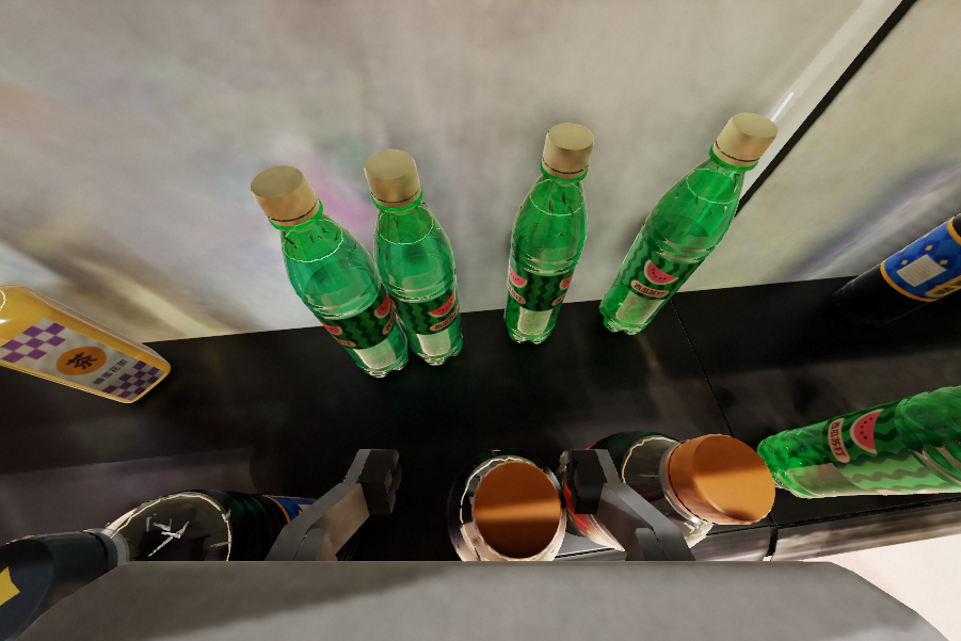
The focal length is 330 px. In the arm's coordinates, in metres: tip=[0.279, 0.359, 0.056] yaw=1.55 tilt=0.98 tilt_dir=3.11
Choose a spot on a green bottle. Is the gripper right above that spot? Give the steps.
Green bottle: at (420, 299)
Going straight down, the gripper lands at: (483, 464)
Error right in the picture: about -0.052 m
Error up in the picture: about 0.132 m
Picture right, in the arm's axes = (cos(yaw), sin(yaw)) = (cos(1.55), sin(1.55)) = (0.021, 1.000)
Picture up, in the arm's axes = (-sin(yaw), cos(yaw)) = (-1.000, 0.021)
Move = error right * picture right + error up * picture up = -0.052 * (0.021, 1.000) + 0.132 * (-1.000, 0.021) = (-0.133, -0.049) m
Goal = tip + move = (0.279, 0.359) + (-0.133, -0.049) = (0.146, 0.310) m
Distance to move = sqrt((-0.133)^2 + (-0.049)^2) = 0.142 m
Lined up (within 0.02 m)? 0.142 >= 0.02, so no
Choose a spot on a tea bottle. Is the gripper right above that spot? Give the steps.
Tea bottle: at (39, 323)
Going straight down, the gripper lands at: (483, 464)
Error right in the picture: about -0.361 m
Error up in the picture: about 0.117 m
Picture right, in the arm's axes = (cos(yaw), sin(yaw)) = (cos(1.55), sin(1.55)) = (0.021, 1.000)
Picture up, in the arm's axes = (-sin(yaw), cos(yaw)) = (-1.000, 0.021)
Move = error right * picture right + error up * picture up = -0.361 * (0.021, 1.000) + 0.117 * (-1.000, 0.021) = (-0.125, -0.359) m
Goal = tip + move = (0.279, 0.359) + (-0.125, -0.359) = (0.154, 0.000) m
Distance to move = sqrt((-0.125)^2 + (-0.359)^2) = 0.380 m
Lined up (within 0.02 m)? 0.380 >= 0.02, so no
